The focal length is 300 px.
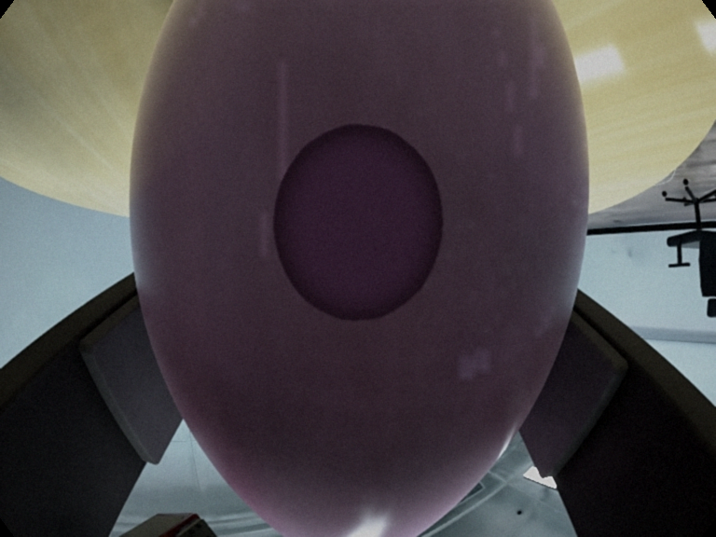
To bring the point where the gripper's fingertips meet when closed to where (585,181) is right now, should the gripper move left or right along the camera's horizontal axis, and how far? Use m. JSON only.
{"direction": "right", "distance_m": 0.024}

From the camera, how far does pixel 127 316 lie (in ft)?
0.115

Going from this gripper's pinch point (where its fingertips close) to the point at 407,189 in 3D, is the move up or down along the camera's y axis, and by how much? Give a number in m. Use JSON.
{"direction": "up", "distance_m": 0.016}

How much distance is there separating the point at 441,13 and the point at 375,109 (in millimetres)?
10

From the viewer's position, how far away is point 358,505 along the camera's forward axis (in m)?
0.023

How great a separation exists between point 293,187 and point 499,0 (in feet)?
0.079

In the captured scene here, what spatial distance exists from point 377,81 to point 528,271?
1.6 centimetres

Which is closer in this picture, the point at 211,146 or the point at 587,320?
the point at 211,146

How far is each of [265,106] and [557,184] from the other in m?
0.022

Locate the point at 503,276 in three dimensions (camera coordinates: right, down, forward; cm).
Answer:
(1.0, 0.1, 1.9)

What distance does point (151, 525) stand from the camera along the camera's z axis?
5.50 inches

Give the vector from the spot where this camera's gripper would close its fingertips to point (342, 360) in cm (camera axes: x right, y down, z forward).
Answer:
(0.0, -0.5, -4.7)

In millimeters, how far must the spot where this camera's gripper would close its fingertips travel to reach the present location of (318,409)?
46

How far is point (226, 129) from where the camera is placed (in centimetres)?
1.7

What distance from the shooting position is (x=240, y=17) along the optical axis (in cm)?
1.6

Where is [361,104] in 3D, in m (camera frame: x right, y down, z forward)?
(0.000, -0.010, 0.016)

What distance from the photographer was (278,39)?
0.016 metres

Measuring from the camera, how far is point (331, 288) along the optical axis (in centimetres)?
1.9

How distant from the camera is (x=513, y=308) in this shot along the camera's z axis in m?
0.020

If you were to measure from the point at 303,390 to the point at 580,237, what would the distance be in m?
0.028

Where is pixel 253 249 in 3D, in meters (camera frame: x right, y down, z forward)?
(-0.006, -0.001, 0.018)

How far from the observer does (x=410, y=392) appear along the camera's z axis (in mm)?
19
